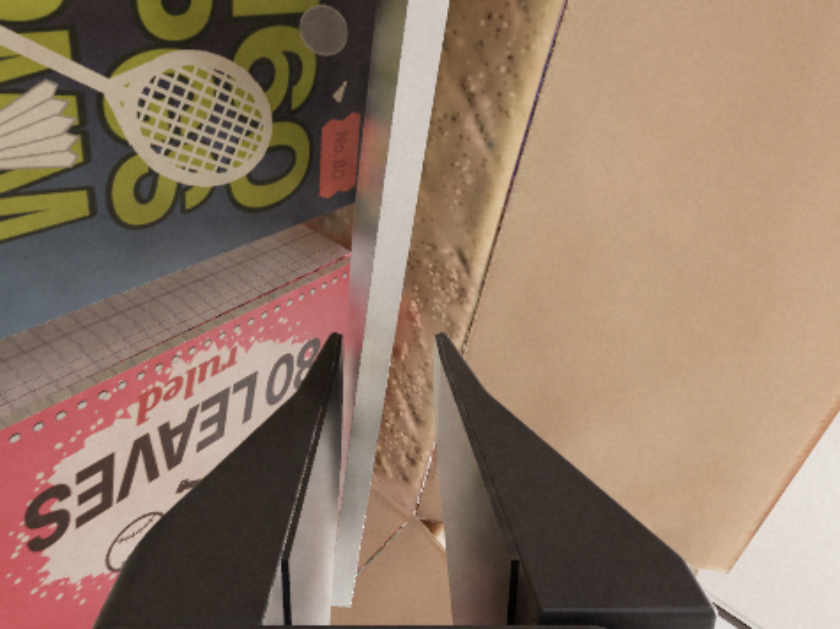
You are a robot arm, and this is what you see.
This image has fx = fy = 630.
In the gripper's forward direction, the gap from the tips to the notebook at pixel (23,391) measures 0.059 m.
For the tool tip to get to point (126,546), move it 0.111 m to the left, 0.135 m down and 0.091 m forward.
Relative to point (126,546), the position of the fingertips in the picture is higher.
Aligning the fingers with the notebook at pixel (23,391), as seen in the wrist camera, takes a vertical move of 0.042 m down.
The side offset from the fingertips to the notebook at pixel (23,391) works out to 0.124 m to the left.
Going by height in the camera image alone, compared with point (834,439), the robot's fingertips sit higher.
